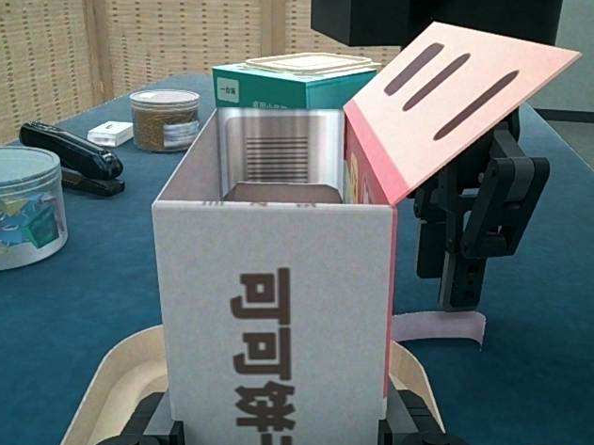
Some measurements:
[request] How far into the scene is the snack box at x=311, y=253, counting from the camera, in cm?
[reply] 10.8 cm
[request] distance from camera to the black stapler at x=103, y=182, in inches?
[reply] 23.2 in
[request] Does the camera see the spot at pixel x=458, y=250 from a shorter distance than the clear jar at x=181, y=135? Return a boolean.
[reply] true
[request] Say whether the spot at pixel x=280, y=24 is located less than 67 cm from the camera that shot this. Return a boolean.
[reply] false
